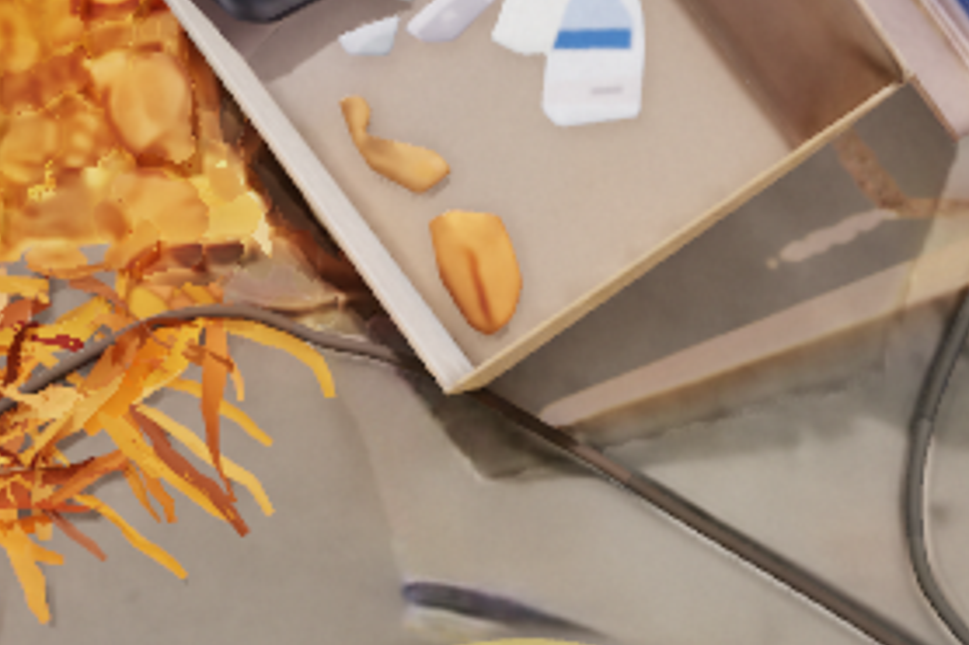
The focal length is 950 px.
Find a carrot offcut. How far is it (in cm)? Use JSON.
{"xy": [395, 162], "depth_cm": 44.0}
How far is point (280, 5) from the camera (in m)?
0.422
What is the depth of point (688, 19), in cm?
40.6
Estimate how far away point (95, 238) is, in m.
0.446
